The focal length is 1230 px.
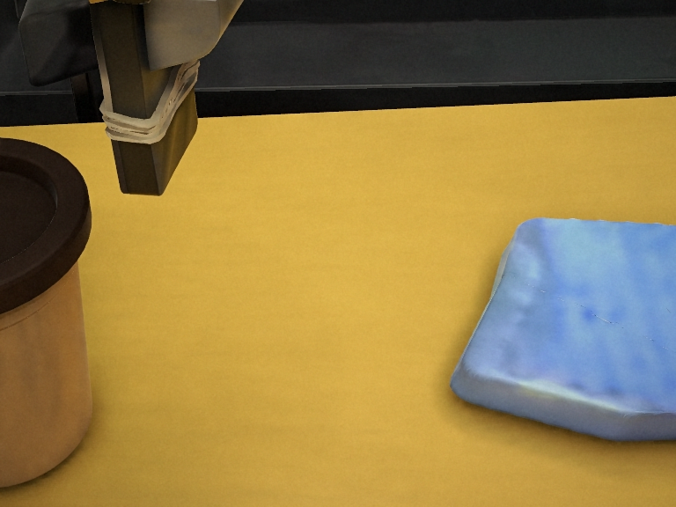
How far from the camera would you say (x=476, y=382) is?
0.825ft

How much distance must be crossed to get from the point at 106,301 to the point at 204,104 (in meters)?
0.134

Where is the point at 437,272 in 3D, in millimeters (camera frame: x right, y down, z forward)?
(24, 5, 294)

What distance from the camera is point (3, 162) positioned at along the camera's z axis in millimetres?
236

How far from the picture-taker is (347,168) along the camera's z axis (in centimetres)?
32.7

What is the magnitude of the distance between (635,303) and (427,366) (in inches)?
1.84

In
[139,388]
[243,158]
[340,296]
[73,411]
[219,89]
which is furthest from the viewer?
[219,89]

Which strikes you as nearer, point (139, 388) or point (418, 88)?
point (139, 388)

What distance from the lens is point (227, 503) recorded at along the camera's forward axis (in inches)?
9.50

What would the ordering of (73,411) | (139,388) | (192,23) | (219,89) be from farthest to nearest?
(219,89)
(139,388)
(73,411)
(192,23)

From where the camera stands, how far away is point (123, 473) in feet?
0.812

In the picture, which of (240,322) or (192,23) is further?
(240,322)

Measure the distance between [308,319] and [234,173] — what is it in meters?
0.061

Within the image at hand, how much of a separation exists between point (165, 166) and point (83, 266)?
0.104 m

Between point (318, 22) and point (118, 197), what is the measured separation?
5.65 inches

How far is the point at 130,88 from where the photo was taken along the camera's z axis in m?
0.186

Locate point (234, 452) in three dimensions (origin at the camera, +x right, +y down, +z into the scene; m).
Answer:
(-0.021, 0.041, 0.251)

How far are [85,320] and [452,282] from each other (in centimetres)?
8.6

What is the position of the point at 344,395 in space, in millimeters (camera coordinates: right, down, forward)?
(1, 30, 263)

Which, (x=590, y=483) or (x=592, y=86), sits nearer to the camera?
(x=590, y=483)

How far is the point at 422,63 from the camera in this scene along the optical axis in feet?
1.353

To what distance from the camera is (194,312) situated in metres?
0.284

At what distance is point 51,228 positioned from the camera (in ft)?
0.712
